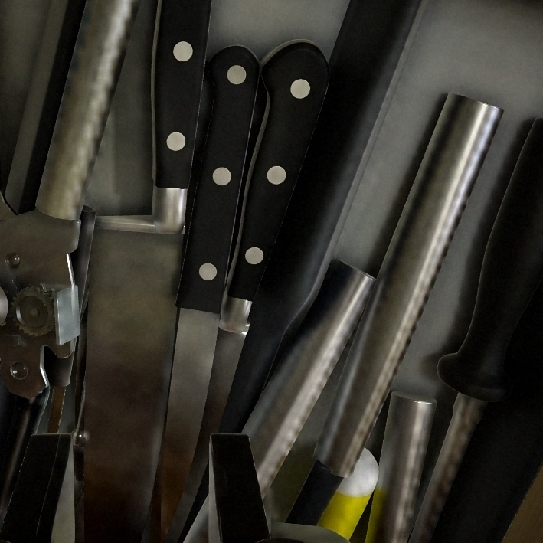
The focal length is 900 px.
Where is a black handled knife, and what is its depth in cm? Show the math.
Location: (201, 269)
Edge pixels: (172, 522), (237, 44)
Size in pixels = sqrt((237 - 172)^2 + (522 - 44)^2) = 482 px
Real size ≈ 20.5 cm
Distance = focal length * real size / size in pixels = 900 * 20.5 / 482 = 38.3 cm
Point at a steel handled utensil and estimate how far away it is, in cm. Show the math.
Location: (362, 390)
Edge pixels: (366, 304), (417, 325)
Size in pixels = sqrt((417 - 366)^2 + (325 - 304)^2) = 55 px
Real size ≈ 2.1 cm
Distance = focal length * real size / size in pixels = 900 * 2.1 / 55 = 34.4 cm
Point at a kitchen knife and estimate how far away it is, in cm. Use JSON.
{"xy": [113, 499], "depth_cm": 40.3}
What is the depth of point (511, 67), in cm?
34.2
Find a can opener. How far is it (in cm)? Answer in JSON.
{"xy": [22, 263], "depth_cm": 33.9}
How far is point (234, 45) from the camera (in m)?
0.335
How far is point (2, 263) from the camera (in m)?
0.342
